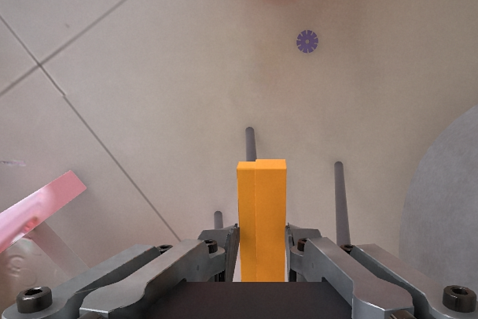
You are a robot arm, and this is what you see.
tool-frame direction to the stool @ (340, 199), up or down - down
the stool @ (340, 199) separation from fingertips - 32 centimeters
